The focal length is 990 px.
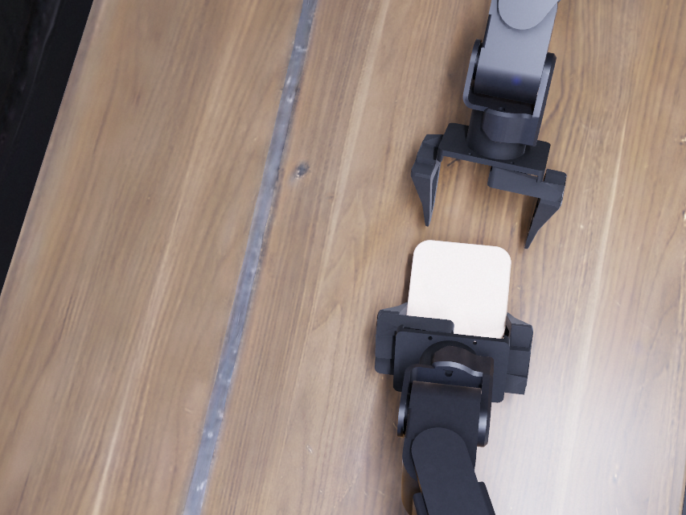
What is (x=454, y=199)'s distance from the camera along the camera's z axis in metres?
1.058

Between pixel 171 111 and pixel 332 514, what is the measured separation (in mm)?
480

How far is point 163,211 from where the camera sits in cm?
108.8

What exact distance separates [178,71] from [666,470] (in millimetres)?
675

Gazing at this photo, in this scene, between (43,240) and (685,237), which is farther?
(43,240)

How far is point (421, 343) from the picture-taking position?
0.896 m

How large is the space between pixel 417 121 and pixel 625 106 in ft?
0.729

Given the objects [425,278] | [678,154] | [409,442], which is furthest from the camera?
[678,154]

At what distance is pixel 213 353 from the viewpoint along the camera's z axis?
40.84 inches

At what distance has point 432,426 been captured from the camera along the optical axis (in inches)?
31.19

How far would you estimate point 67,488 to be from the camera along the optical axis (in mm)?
1013

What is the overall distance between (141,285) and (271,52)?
0.303m

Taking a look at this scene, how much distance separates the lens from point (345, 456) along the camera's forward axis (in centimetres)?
99.4

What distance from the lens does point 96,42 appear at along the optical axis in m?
1.156

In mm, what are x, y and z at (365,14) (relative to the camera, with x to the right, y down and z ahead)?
(26, -277, 1130)

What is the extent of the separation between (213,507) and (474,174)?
440mm

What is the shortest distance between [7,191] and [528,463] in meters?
0.699

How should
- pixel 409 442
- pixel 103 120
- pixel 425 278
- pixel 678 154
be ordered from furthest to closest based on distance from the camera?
pixel 103 120 → pixel 678 154 → pixel 425 278 → pixel 409 442

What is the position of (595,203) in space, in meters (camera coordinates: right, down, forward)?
(0.264, -0.057, 1.041)

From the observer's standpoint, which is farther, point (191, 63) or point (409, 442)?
point (191, 63)

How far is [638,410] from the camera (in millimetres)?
978

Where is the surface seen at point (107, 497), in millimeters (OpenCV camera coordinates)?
(-240, 245, 1007)

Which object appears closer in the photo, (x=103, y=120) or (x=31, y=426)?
(x=31, y=426)
